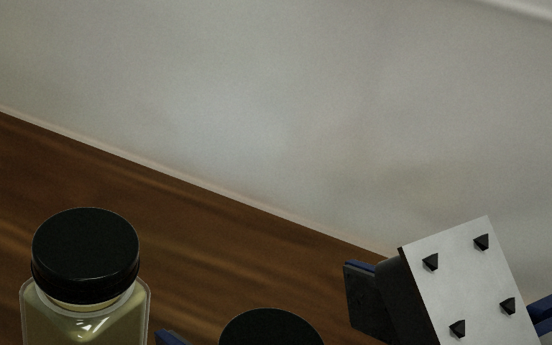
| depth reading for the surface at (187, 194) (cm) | 49 |
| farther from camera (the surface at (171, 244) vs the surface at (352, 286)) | surface at (171, 244) |
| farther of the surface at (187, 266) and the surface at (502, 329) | surface at (187, 266) |
